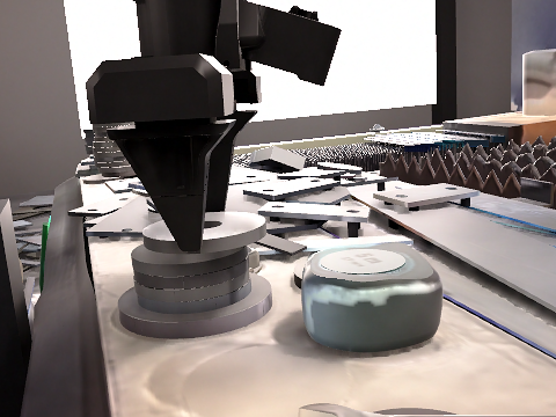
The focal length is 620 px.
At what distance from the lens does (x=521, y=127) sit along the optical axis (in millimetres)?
1296

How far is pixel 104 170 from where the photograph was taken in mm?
975

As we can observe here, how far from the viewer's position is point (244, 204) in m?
0.631

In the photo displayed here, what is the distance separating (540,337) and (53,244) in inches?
23.71

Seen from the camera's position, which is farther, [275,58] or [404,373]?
[275,58]

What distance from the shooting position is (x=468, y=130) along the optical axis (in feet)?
4.648

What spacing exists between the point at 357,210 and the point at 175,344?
0.928 feet

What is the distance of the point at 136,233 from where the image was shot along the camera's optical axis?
590mm

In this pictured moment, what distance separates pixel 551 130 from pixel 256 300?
3.709ft

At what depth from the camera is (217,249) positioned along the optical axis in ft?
1.104

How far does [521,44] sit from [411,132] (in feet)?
1.205

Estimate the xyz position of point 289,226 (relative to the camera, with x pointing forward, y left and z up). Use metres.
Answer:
(0.561, -0.010, -0.016)

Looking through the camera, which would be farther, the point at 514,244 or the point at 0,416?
the point at 0,416

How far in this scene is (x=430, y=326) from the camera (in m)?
0.325

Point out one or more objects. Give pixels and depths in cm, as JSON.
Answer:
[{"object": "grey metal disc", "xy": [178, 293], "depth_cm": 36.1}, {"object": "grey solid disc", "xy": [249, 306], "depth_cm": 37.0}, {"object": "teal tape measure", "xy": [351, 282], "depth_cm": 31.4}]

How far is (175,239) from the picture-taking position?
328mm

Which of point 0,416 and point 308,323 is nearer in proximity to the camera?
point 308,323

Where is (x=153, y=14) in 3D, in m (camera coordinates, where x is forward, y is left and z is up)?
(0.324, 0.066, 0.103)
